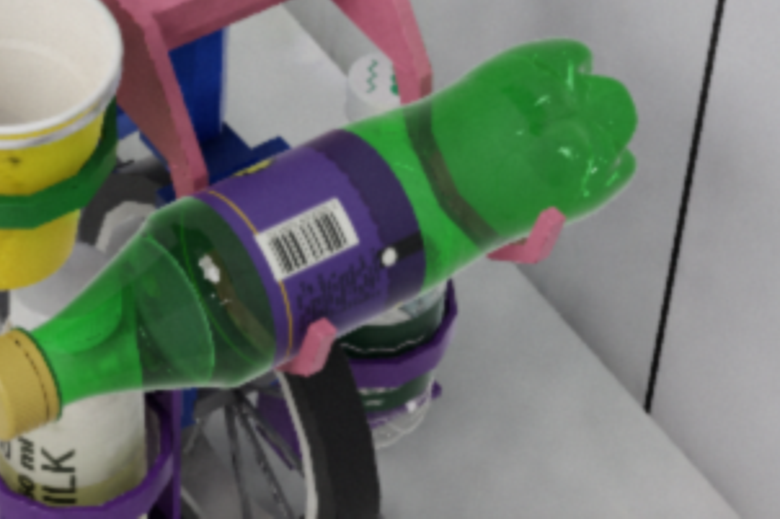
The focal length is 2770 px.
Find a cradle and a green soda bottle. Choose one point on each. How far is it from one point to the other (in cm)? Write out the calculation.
Cradle: at (176, 16), depth ≈ 91.0 cm
Green soda bottle: at (187, 293), depth ≈ 85.5 cm
Offset in the image plane ≈ 8.4 cm
Depth offset = 91.0 - 85.5 = 5.5 cm
Total distance = sqrt(offset in the image plane^2 + depth offset^2) = sqrt(8.4^2 + 5.5^2) = 10.0 cm
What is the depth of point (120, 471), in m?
1.012
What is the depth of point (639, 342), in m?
1.173
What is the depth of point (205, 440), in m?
1.124
